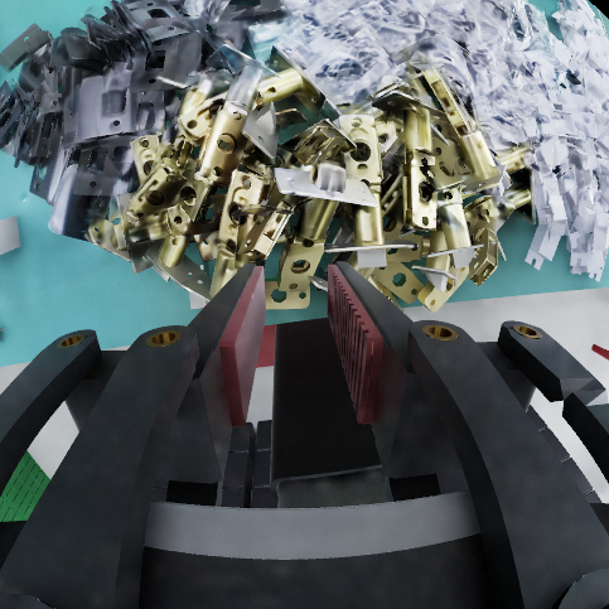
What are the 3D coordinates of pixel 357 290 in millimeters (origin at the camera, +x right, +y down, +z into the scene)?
(15, -4, 86)

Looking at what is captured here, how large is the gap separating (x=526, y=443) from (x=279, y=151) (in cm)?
20.7

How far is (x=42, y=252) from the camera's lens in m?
0.237

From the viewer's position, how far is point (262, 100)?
17.3 centimetres

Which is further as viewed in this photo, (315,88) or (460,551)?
(315,88)

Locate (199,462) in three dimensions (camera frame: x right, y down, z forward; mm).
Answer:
(-18, 28, 48)

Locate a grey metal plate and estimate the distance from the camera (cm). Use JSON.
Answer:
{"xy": [145, 15], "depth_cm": 14.9}

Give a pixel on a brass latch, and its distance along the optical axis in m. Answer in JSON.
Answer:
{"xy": [375, 251], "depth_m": 0.193}

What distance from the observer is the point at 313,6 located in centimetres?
15.8

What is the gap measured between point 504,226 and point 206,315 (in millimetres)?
302

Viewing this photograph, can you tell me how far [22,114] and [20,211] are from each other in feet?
0.330

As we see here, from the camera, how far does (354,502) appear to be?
292 mm

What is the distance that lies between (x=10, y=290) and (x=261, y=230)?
0.318 meters

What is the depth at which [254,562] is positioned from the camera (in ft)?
0.059

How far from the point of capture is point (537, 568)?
1.1cm

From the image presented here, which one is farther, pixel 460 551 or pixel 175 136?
pixel 175 136

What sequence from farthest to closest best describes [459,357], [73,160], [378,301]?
1. [73,160]
2. [378,301]
3. [459,357]

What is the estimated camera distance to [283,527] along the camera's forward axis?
2.1 centimetres

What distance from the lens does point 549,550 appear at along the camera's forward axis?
0.012 meters
